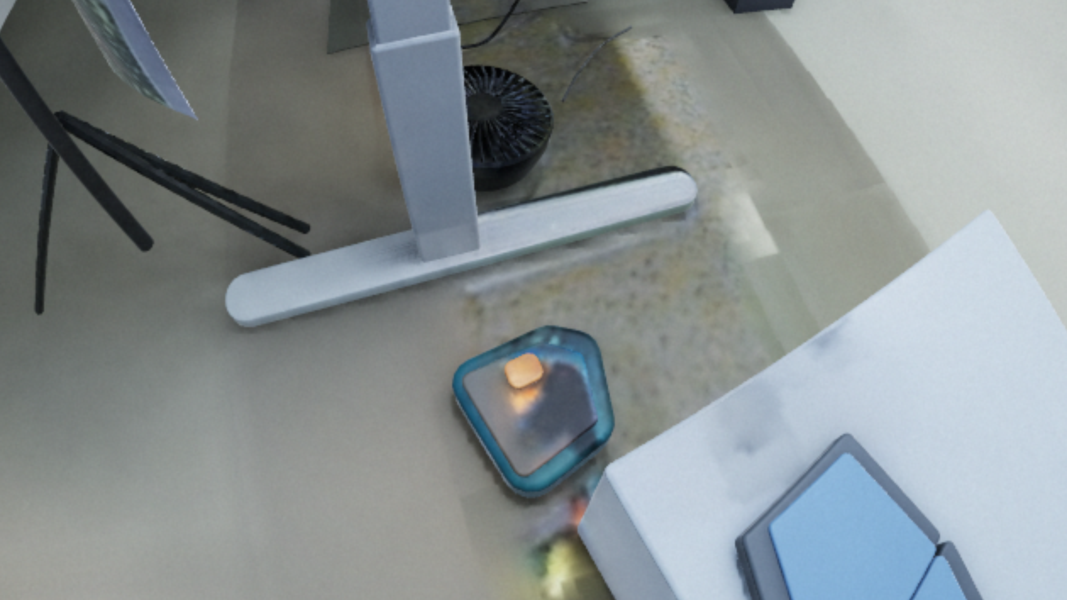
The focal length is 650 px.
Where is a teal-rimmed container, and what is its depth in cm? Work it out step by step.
Pixel: (558, 385)
Opposite edges: (479, 440), (606, 377)
Span in the image = √((606 - 479)² + (440 - 377)²) = 142 px
True span ≈ 16.1 cm
Depth = focal length × true span / span in the image = 650 × 16.1 / 142 = 73.7 cm
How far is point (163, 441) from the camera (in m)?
0.671
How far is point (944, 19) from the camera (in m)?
1.311
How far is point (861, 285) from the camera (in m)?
0.888
